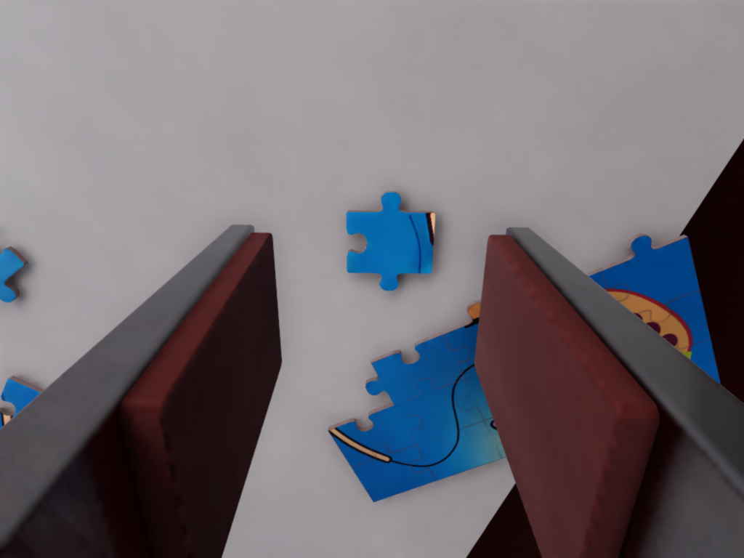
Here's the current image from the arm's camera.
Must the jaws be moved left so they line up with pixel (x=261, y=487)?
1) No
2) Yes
2
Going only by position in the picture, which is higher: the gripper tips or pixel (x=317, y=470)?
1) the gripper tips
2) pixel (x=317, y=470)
1
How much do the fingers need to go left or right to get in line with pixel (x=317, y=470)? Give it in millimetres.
17 millimetres to the left
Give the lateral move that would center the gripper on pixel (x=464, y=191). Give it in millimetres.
20 millimetres to the right
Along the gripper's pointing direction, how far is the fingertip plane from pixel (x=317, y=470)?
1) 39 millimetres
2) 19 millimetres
1
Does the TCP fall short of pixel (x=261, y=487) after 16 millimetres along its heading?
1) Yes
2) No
1
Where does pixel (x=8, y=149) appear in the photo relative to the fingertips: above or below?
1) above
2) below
1
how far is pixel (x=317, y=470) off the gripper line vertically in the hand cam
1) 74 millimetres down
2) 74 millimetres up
1
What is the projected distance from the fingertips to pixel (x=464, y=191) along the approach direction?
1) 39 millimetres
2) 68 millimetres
1
